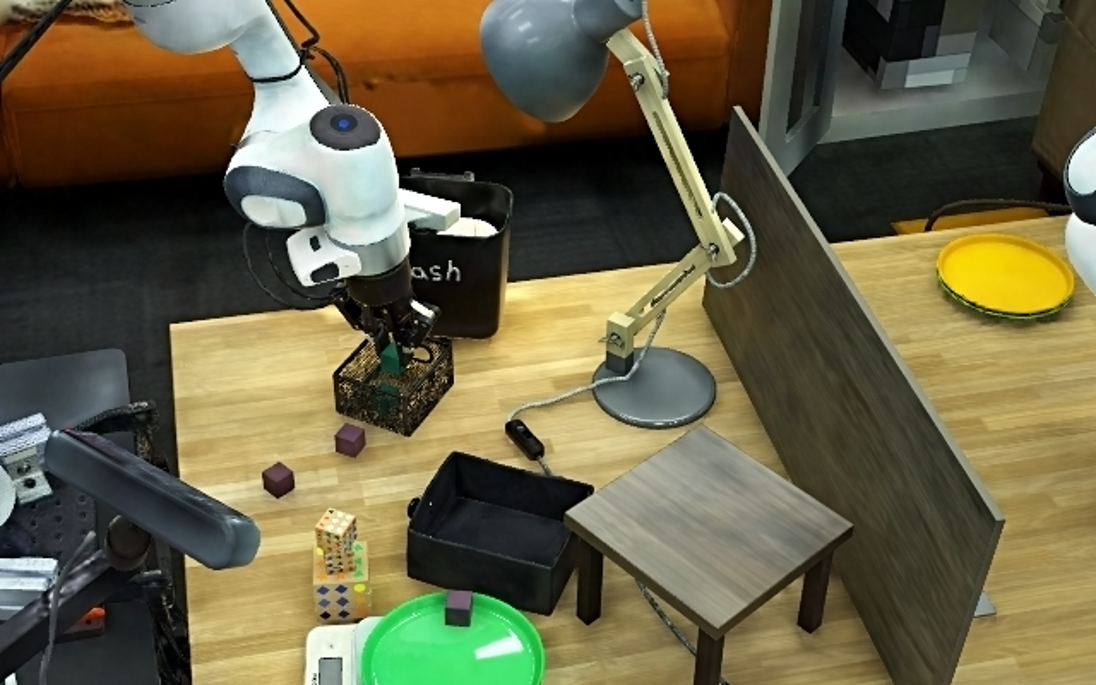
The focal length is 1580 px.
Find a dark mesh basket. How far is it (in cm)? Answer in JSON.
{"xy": [369, 389], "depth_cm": 181.4}
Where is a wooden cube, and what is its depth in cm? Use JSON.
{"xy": [355, 586], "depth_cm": 158.1}
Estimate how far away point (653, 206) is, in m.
3.541
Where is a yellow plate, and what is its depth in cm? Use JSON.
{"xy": [990, 274], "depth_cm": 207.7}
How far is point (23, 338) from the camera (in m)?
3.135
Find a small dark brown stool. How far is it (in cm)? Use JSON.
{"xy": [761, 528], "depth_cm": 151.5}
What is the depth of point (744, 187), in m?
1.851
